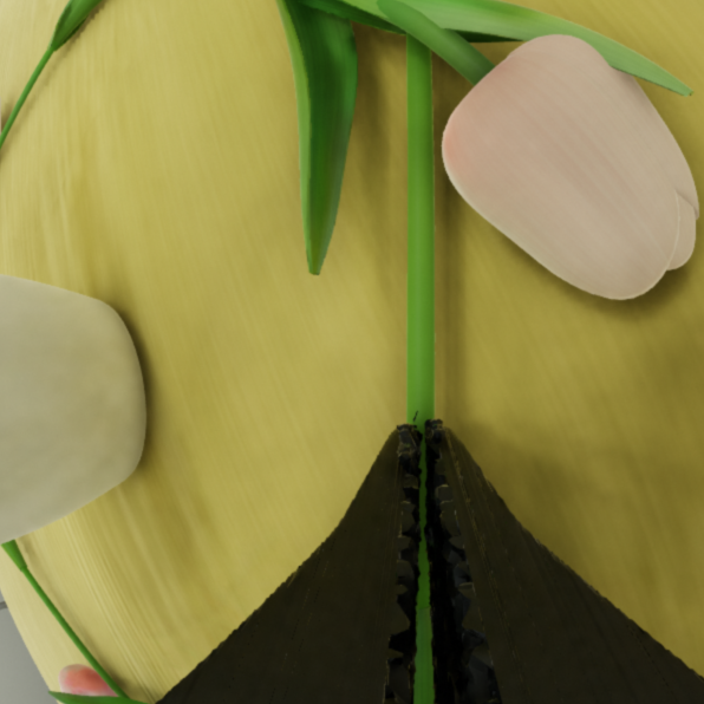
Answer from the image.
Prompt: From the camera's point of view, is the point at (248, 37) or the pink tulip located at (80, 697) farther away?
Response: I'd go with the pink tulip located at (80, 697).

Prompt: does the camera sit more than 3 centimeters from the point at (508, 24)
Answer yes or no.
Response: Yes.

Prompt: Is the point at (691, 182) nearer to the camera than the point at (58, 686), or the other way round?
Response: The point at (691, 182), I think.

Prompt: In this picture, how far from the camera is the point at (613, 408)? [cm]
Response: I'd estimate 8.2 centimeters.

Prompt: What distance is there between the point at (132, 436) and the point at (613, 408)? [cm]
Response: Looks like 14.2 centimeters.

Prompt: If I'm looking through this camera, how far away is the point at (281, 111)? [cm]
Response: Somewhere near 11.8 centimeters.

